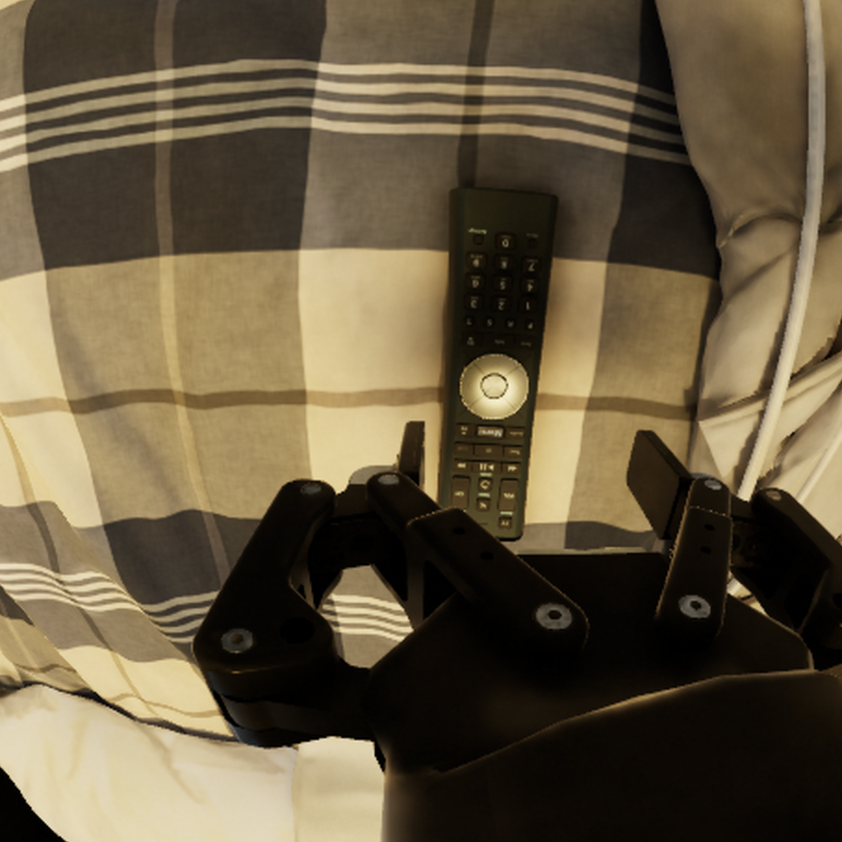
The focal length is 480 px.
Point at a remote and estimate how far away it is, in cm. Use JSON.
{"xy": [497, 321], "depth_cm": 22.0}
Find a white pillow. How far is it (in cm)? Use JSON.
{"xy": [208, 789], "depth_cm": 35.0}
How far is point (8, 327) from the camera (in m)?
0.189
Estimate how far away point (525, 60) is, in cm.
18.1
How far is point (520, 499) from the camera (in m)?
0.258
